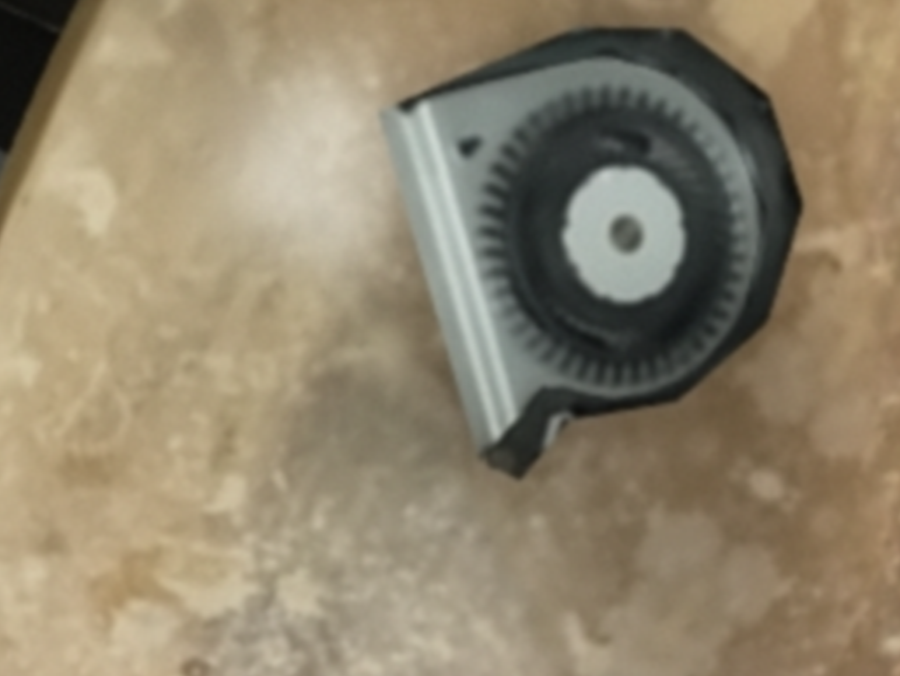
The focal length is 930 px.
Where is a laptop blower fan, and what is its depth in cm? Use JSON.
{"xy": [593, 169], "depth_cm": 11.8}
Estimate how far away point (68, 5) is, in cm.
43.8
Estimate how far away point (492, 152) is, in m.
0.117
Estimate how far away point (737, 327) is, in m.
0.126
